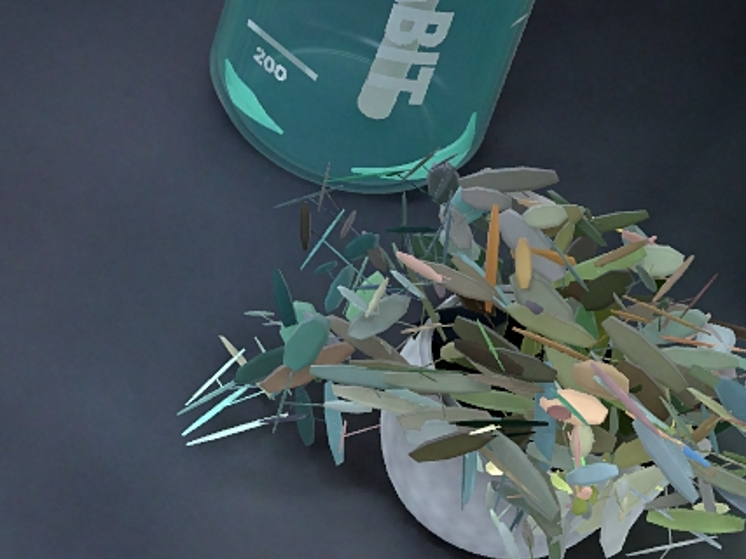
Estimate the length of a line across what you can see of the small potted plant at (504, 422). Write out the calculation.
Real size ~ 8.5 cm
Edge pixels: (457, 546), (586, 208)
Size in pixels = sqrt((586 - 457)**2 + (546 - 208)**2) = 362 px
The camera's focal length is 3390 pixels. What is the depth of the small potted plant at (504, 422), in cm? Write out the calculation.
Distance from the camera = focal length * real size / size in pixels = 3390 * 8.5 / 362 = 79.6 cm
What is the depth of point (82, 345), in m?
0.822
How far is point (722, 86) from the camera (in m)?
0.970
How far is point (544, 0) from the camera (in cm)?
97.4
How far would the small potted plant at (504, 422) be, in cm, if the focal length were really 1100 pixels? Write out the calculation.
Distance from the camera = focal length * real size / size in pixels = 1100 * 8.5 / 362 = 25.8 cm
